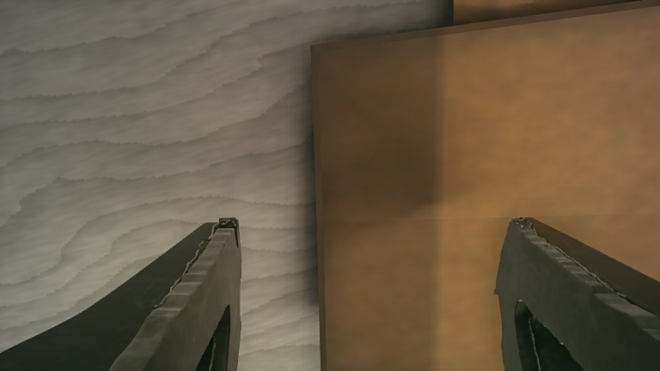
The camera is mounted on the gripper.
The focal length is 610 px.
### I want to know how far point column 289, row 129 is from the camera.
4.8 inches

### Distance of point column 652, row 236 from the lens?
4.6 inches

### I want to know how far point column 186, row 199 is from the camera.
4.9 inches

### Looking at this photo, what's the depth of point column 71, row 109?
4.6 inches

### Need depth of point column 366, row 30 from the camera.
4.6 inches

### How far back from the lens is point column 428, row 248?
4.5 inches

